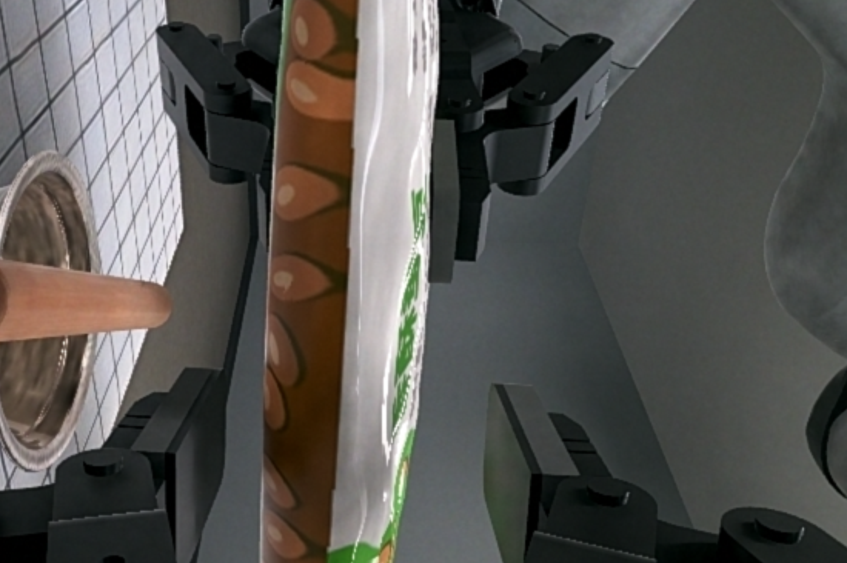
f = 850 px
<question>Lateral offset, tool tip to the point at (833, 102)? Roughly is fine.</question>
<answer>right: 23 centimeters</answer>
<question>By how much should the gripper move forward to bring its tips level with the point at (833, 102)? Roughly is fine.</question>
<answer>~31 centimeters</answer>
